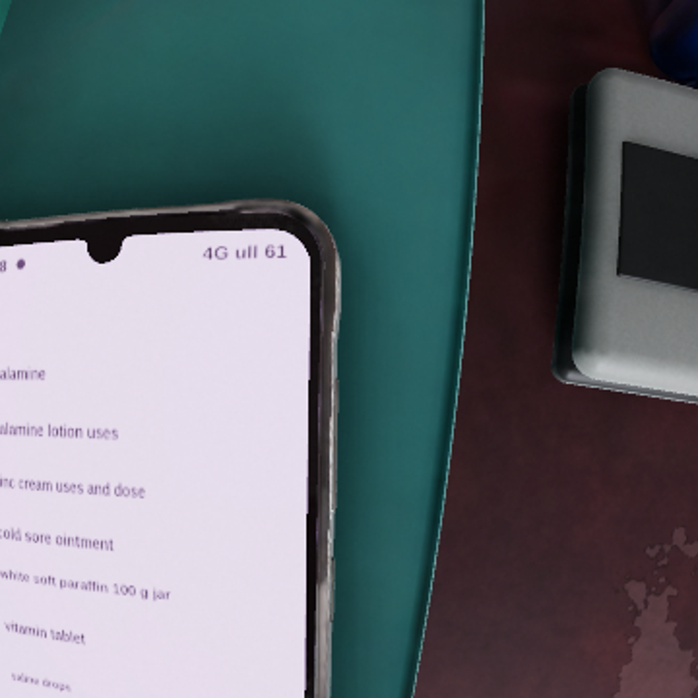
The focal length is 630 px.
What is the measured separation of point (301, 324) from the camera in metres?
0.096

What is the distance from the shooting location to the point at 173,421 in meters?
0.096

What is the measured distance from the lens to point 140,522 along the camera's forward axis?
0.313 ft

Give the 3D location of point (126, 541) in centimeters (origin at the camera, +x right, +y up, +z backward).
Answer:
(-3.6, -3.1, -9.5)

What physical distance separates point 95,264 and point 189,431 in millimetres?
32

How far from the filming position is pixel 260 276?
97mm

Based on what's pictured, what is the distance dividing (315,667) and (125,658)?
0.109 feet

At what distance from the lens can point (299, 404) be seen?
0.095m

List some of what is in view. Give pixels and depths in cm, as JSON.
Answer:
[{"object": "smartphone", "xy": [70, 443], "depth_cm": 9.7}]

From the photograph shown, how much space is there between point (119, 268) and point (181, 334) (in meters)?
0.016

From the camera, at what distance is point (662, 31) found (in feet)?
3.158

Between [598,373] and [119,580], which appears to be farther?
[598,373]

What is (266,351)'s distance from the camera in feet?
0.316

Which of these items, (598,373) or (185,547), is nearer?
(185,547)

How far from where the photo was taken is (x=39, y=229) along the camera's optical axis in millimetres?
100

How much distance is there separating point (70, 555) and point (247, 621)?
3.2 cm

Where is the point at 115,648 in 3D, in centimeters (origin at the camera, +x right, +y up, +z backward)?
(-4.0, -5.1, -9.4)
